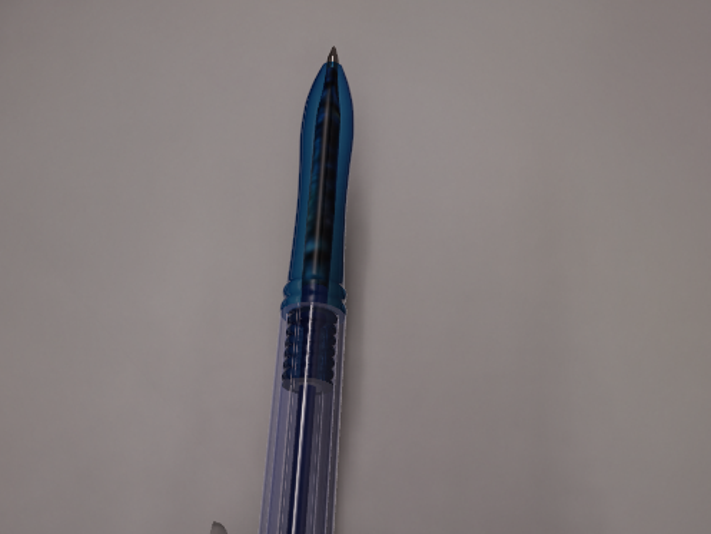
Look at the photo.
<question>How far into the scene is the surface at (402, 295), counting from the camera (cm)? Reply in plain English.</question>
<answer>The range from the camera to the surface at (402, 295) is 16.2 centimetres.</answer>
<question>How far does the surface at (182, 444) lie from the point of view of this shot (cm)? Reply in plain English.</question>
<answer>The camera is separated from the surface at (182, 444) by 14.5 centimetres.</answer>
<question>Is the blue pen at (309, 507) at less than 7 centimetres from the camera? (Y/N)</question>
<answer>N</answer>
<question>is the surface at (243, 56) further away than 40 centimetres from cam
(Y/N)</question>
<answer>N</answer>
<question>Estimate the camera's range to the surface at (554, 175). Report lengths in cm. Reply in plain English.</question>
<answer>Seen from the camera, the surface at (554, 175) lies at a depth of 17.7 centimetres.</answer>
